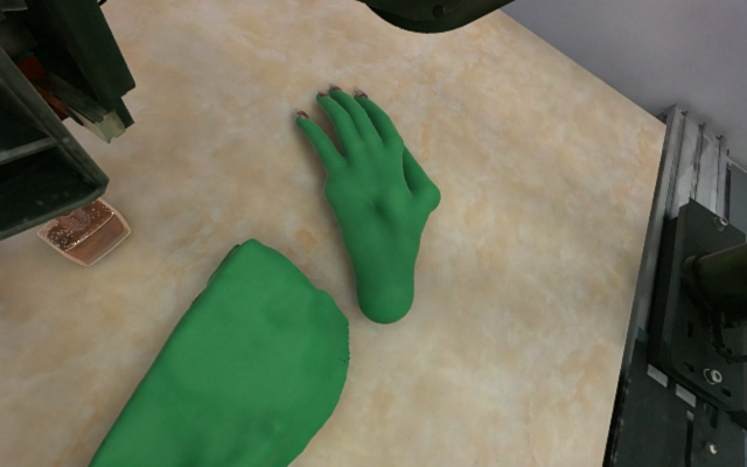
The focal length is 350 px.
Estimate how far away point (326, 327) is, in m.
0.200
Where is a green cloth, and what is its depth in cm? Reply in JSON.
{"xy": [239, 397], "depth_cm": 16.4}
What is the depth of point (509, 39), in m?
0.452
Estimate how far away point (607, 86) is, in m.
0.471
